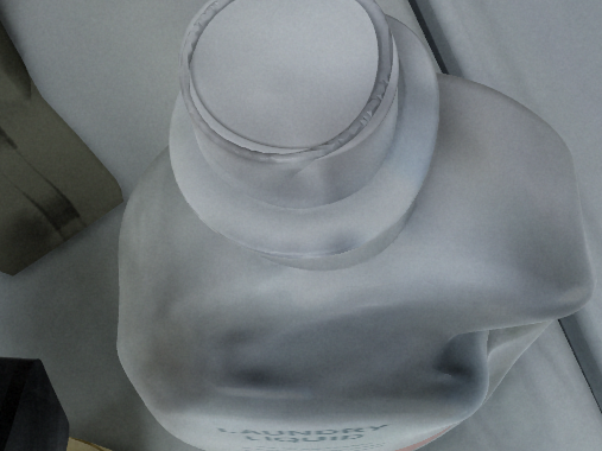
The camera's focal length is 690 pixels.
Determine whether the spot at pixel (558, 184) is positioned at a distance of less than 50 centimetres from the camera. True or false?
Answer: true
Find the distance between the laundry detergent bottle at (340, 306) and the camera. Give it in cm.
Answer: 17.6 centimetres, roughly.
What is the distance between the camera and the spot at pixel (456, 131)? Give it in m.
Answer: Depth: 0.189 metres.
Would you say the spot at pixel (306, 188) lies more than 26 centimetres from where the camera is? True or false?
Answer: false
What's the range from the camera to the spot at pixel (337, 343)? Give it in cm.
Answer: Around 19.2 centimetres.
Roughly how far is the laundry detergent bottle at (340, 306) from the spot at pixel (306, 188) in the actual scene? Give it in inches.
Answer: Around 2.0 inches, point to point.
